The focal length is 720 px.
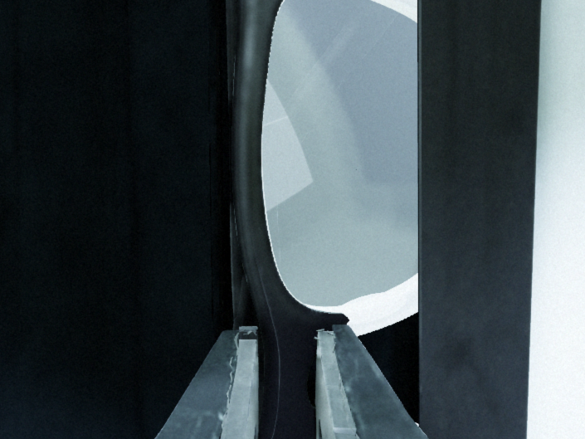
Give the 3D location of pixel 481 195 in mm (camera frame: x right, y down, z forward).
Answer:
(28, -4, 107)

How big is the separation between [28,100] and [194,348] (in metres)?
0.05

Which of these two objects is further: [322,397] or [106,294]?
[106,294]

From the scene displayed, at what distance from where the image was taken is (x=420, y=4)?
0.10 m

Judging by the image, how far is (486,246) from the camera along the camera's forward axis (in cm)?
10.9

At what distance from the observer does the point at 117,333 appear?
0.14 meters

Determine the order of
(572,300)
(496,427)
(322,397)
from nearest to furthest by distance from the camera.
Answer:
(322,397) < (496,427) < (572,300)

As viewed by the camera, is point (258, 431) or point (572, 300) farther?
point (572, 300)

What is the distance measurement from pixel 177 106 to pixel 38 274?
0.04 m

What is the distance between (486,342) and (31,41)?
89mm

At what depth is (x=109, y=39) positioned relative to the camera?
0.13 meters

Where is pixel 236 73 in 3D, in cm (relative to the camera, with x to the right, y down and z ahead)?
(-0.8, -2.1, 10.3)

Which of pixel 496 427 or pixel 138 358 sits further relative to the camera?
pixel 138 358

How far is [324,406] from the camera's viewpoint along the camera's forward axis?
0.09 m

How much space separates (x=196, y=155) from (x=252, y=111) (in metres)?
0.03

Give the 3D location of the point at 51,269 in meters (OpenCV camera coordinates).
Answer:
(-0.043, 0.009, 0.127)

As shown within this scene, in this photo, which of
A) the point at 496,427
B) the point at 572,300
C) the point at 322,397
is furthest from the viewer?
the point at 572,300

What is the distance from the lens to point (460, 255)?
0.353 feet

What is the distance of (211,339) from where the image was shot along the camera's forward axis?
127 mm

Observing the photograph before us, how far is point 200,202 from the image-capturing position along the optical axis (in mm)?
125

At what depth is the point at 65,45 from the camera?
0.12m

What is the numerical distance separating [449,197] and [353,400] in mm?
37

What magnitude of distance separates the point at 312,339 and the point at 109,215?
4.7cm
